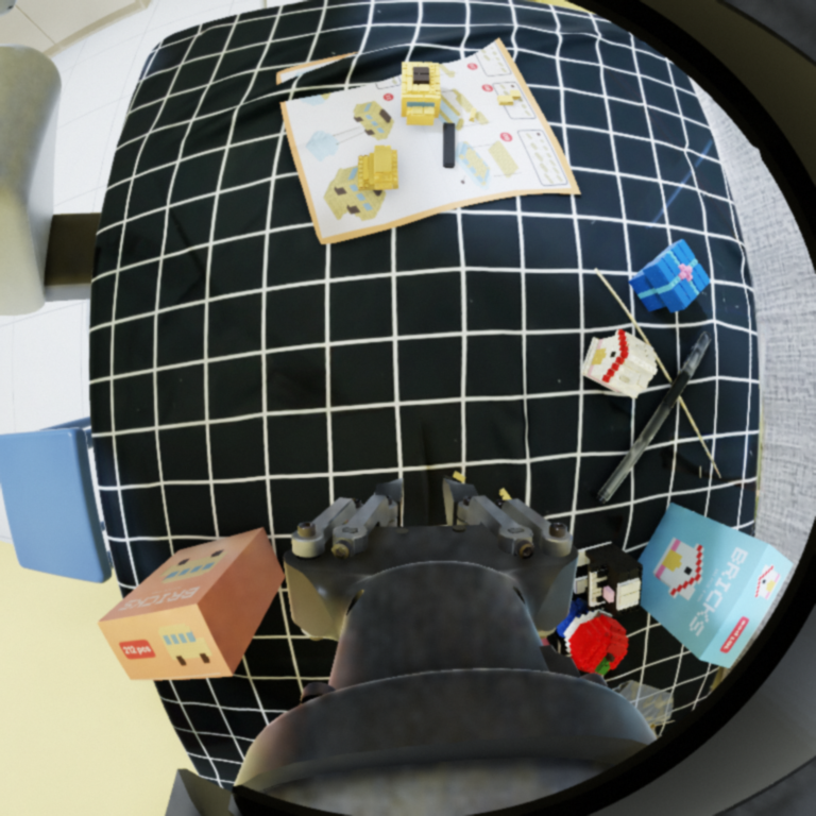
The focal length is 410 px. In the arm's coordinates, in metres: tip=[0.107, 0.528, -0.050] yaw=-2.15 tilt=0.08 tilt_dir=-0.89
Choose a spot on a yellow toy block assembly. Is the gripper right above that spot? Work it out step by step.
Yellow toy block assembly: at (386, 176)
Where the gripper would land: (420, 472)
Gap right in the image: about -0.026 m
Gap up in the image: about 0.193 m
Image right, in the arm's axes = (cos(yaw), sin(yaw)) = (cos(-2.15), sin(-2.15)) = (-0.547, -0.837)
Image up, in the arm's axes = (-sin(yaw), cos(yaw)) = (0.837, -0.547)
Move = gap right * image right + gap up * image up = -0.026 * (-0.547, -0.837) + 0.193 * (0.837, -0.547) = (0.176, -0.084) m
Target = tip + move = (0.107, 0.528) + (0.176, -0.084) = (0.283, 0.444) m
Distance to move = sqrt(0.176^2 + (-0.084)^2) = 0.195 m
Lined up (within 0.02 m)? 0.195 >= 0.02, so no
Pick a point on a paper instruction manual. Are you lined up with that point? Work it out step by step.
Paper instruction manual: at (526, 139)
Where the gripper would land: (420, 472)
Gap right in the image: about 0.076 m
Gap up in the image: about 0.243 m
Image right, in the arm's axes = (cos(yaw), sin(yaw)) = (cos(-2.15), sin(-2.15)) = (-0.547, -0.837)
Image up, in the arm's axes = (-sin(yaw), cos(yaw)) = (0.837, -0.547)
Move = gap right * image right + gap up * image up = 0.076 * (-0.547, -0.837) + 0.243 * (0.837, -0.547) = (0.162, -0.197) m
Target = tip + move = (0.107, 0.528) + (0.162, -0.197) = (0.269, 0.331) m
Distance to move = sqrt(0.162^2 + (-0.197)^2) = 0.255 m
Lined up (within 0.02 m)? 0.255 >= 0.02, so no
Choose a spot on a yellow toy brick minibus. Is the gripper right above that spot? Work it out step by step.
Yellow toy brick minibus: at (428, 103)
Where the gripper would land: (420, 472)
Gap right in the image: about 0.001 m
Gap up in the image: about 0.254 m
Image right, in the arm's axes = (cos(yaw), sin(yaw)) = (cos(-2.15), sin(-2.15)) = (-0.547, -0.837)
Image up, in the arm's axes = (-sin(yaw), cos(yaw)) = (0.837, -0.547)
Move = gap right * image right + gap up * image up = 0.001 * (-0.547, -0.837) + 0.254 * (0.837, -0.547) = (0.212, -0.140) m
Target = tip + move = (0.107, 0.528) + (0.212, -0.140) = (0.319, 0.388) m
Distance to move = sqrt(0.212^2 + (-0.140)^2) = 0.254 m
Lined up (within 0.02 m)? 0.254 >= 0.02, so no
